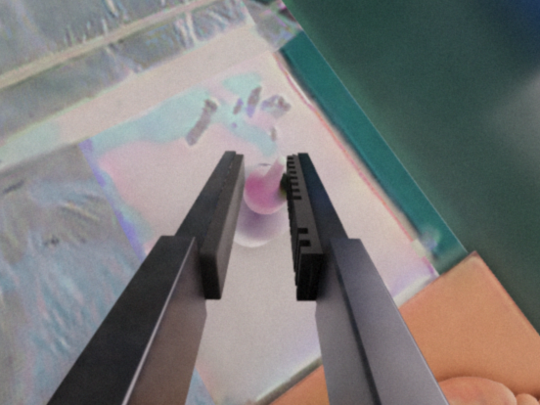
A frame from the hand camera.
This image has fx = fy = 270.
Input: I need to know if the surface at x=337, y=113 is closer than 8 centimeters to the camera. True or false?
Output: false
Input: Which one is less deep in the scene, the surface at x=509, y=130 or the surface at x=393, y=182? Tell me briefly.
Output: I'd say the surface at x=393, y=182.
Input: Give the depth of the surface at x=534, y=345 relative to the camera. I need it in cm. Tell me briefly.
Output: Maybe 16.9 centimeters.
